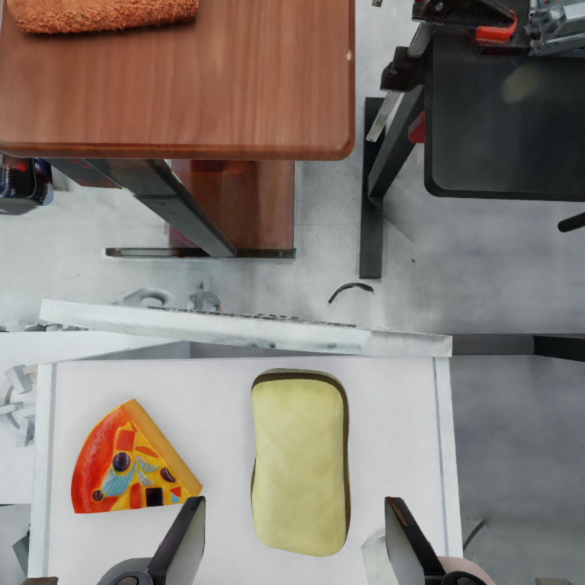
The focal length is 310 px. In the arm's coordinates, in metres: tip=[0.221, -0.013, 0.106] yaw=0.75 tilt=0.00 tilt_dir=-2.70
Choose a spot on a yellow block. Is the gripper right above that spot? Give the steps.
Yellow block: at (291, 516)
Where the gripper would land: (295, 491)
Gap right in the image ≈ -0.002 m
Gap up in the image ≈ -0.011 m
Image right, in the arm's axes = (cos(yaw), sin(yaw)) = (cos(0.75), sin(0.75)) = (0.732, 0.682)
Image up, in the arm's axes = (-sin(yaw), cos(yaw)) = (-0.682, 0.732)
Move = gap right × image right + gap up × image up = -0.002 × (0.732, 0.682) + (-0.011) × (-0.682, 0.732) = (0.006, -0.009) m
Target = tip + move = (0.221, -0.013) + (0.006, -0.009) = (0.227, -0.022) m
Distance to move = √(0.006² + (-0.009)²) = 0.011 m
Lined up (within 0.02 m)? 0.011 < 0.02, so yes
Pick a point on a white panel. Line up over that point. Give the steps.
White panel: at (410, 346)
Where the gripper would land: (295, 491)
Gap right in the image ≈ 0.062 m
Gap up in the image ≈ 0.062 m
Image right, in the arm's axes = (cos(yaw), sin(yaw)) = (cos(0.75), sin(0.75)) = (0.732, 0.682)
Image up, in the arm's axes = (-sin(yaw), cos(yaw)) = (-0.682, 0.732)
Move = gap right × image right + gap up × image up = 0.062 × (0.732, 0.682) + 0.062 × (-0.682, 0.732) = (0.003, 0.088) m
Target = tip + move = (0.221, -0.013) + (0.003, 0.088) = (0.224, 0.075) m
Distance to move = √(0.003² + 0.088²) = 0.088 m
Lined up to begin with (within 0.02 m)? 0.088 ≥ 0.02, so no
